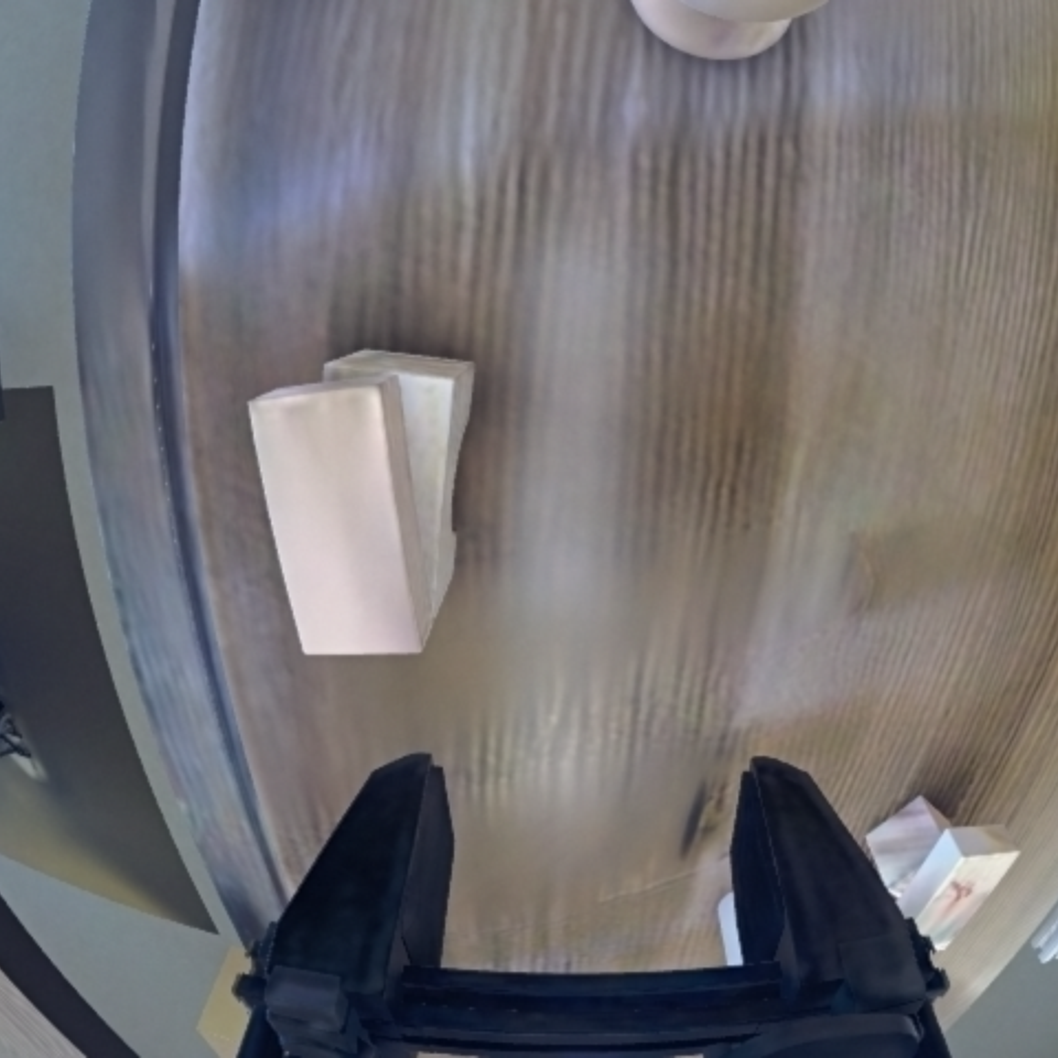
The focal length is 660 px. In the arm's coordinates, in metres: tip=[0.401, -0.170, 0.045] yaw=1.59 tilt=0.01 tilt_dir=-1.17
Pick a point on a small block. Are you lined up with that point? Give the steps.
Small block: pixel (909, 825)
Going straight down, the gripper lands at: (586, 607)
Gap right in the picture ≈ 0.124 m
Gap up in the picture ≈ -0.093 m
Picture right, in the arm's axes = (cos(yaw), sin(yaw)) = (cos(1.59), sin(1.59)) = (-0.019, 1.000)
Picture up, in the arm's axes = (-sin(yaw), cos(yaw)) = (-1.000, -0.019)
Move = gap right * picture right + gap up * picture up = 0.124 * (-0.019, 1.000) + (-0.093) * (-1.000, -0.019) = (0.091, 0.126) m
Target = tip + move = (0.401, -0.170) + (0.091, 0.126) = (0.492, -0.044) m
Distance to move = sqrt(0.091^2 + 0.126^2) = 0.155 m
Lined up (within 0.02 m)? 0.155 >= 0.02, so no
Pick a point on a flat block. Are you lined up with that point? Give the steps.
Flat block: pixel (336, 549)
Going straight down, the gripper lands at: (586, 607)
Gap right in the picture ≈ -0.052 m
Gap up in the picture ≈ 0.037 m
Picture right, in the arm's axes = (cos(yaw), sin(yaw)) = (cos(1.59), sin(1.59)) = (-0.019, 1.000)
Picture up, in the arm's axes = (-sin(yaw), cos(yaw)) = (-1.000, -0.019)
Move = gap right * picture right + gap up * picture up = -0.052 * (-0.019, 1.000) + 0.037 * (-1.000, -0.019) = (-0.036, -0.053) m
Target = tip + move = (0.401, -0.170) + (-0.036, -0.053) = (0.365, -0.223) m
Distance to move = sqrt((-0.036)^2 + (-0.053)^2) = 0.064 m
Lined up (within 0.02 m)? 0.064 >= 0.02, so no
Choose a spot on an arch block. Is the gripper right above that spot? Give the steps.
Arch block: pixel (428, 413)
Going straight down, the gripper lands at: (586, 607)
Gap right in the picture ≈ -0.034 m
Gap up in the picture ≈ 0.062 m
Picture right, in the arm's axes = (cos(yaw), sin(yaw)) = (cos(1.59), sin(1.59)) = (-0.019, 1.000)
Picture up, in the arm's axes = (-sin(yaw), cos(yaw)) = (-1.000, -0.019)
Move = gap right * picture right + gap up * picture up = -0.034 * (-0.019, 1.000) + 0.062 * (-1.000, -0.019) = (-0.061, -0.035) m
Target = tip + move = (0.401, -0.170) + (-0.061, -0.035) = (0.340, -0.205) m
Distance to move = sqrt((-0.061)^2 + (-0.035)^2) = 0.070 m
Lined up (within 0.02 m)? 0.070 >= 0.02, so no
